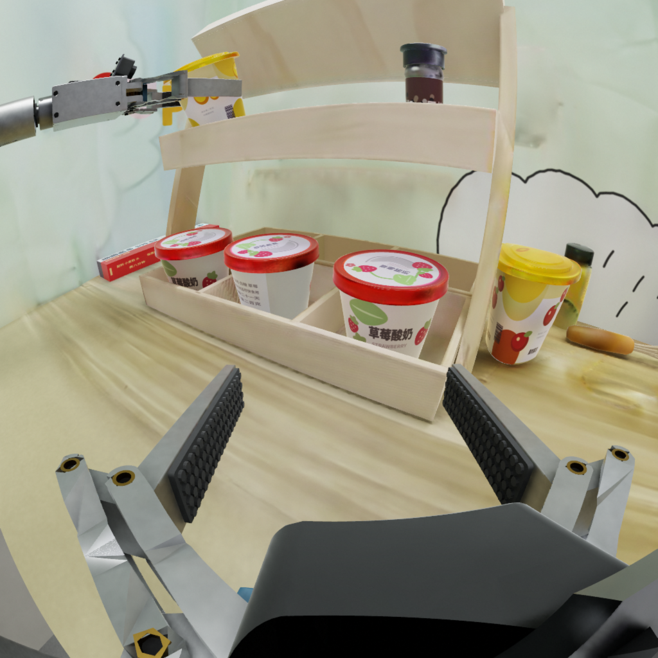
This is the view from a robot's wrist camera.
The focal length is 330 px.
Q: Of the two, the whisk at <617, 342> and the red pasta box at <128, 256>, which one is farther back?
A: My answer is the red pasta box.
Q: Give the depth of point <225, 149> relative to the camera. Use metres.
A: It's roughly 0.310 metres from the lens.
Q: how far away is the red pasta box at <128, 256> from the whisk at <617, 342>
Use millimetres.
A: About 785 millimetres.
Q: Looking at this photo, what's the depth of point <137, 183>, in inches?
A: About 21.6 inches from the camera.
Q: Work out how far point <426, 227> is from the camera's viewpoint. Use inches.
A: The camera is 18.6 inches from point <426, 227>.
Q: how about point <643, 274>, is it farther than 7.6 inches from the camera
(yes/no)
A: yes
